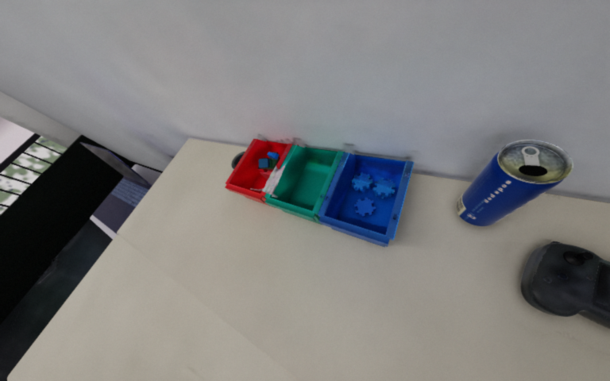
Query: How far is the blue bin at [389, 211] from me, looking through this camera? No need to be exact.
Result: 36 centimeters
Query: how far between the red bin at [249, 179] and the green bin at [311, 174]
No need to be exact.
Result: 16 centimeters
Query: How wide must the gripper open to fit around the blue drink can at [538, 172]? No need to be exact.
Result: 7 centimeters
